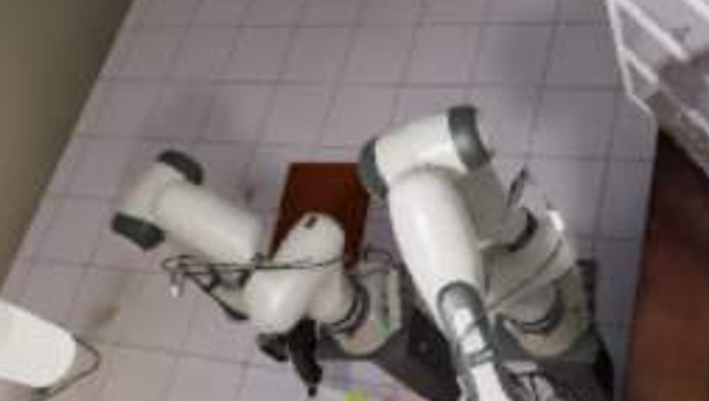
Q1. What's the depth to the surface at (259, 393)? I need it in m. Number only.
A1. 2.76

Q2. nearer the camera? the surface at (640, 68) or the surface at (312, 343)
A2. surface at (640, 68)

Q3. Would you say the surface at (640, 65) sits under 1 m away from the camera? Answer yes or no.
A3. no

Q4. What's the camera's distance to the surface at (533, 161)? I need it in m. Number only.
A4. 2.73

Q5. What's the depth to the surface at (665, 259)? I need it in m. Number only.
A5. 1.48

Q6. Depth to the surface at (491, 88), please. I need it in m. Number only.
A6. 2.95

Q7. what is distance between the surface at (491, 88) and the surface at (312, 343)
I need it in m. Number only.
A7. 1.42

